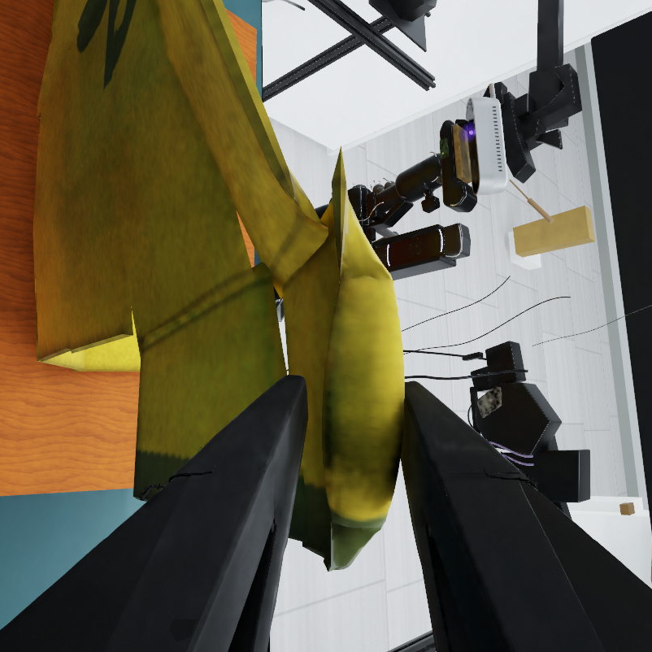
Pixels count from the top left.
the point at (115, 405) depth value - 43 centimetres.
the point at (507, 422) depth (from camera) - 71 centimetres.
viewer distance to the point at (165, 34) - 17 centimetres.
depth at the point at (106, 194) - 24 centimetres.
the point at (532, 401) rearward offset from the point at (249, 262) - 53 centimetres.
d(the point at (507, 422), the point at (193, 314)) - 60 centimetres.
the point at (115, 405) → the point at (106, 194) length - 23 centimetres.
